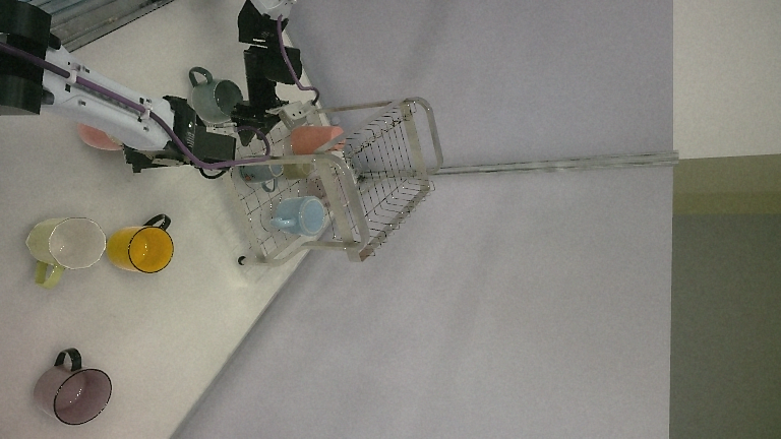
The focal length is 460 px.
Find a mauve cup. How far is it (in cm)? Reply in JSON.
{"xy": [72, 387], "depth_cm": 82.7}
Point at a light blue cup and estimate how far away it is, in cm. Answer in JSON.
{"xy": [303, 221], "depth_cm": 114.3}
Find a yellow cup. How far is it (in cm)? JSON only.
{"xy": [143, 257], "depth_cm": 93.5}
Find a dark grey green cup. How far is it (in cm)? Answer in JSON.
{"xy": [227, 93], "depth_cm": 107.7}
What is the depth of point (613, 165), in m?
1.211
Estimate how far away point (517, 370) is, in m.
0.867
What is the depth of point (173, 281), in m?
1.001
